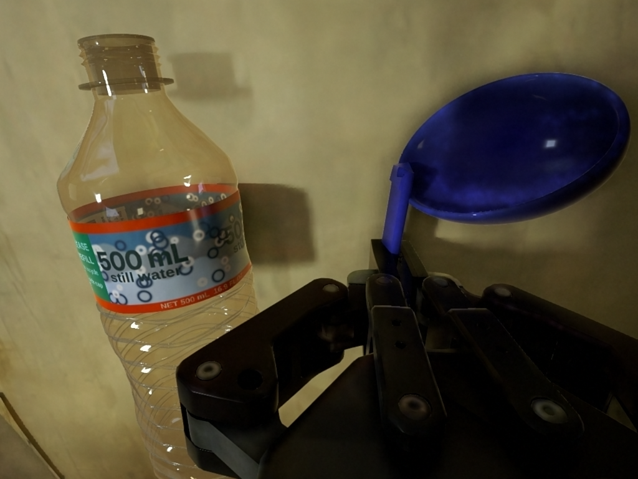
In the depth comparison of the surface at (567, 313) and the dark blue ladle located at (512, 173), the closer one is the surface at (567, 313).
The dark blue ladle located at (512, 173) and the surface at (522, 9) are 6.1 centimetres apart.
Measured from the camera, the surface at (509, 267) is 18.0 centimetres away.
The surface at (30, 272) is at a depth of 20.7 centimetres.
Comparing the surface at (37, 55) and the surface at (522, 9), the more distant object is the surface at (37, 55).
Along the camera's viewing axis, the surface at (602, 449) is 7.0 centimetres out.
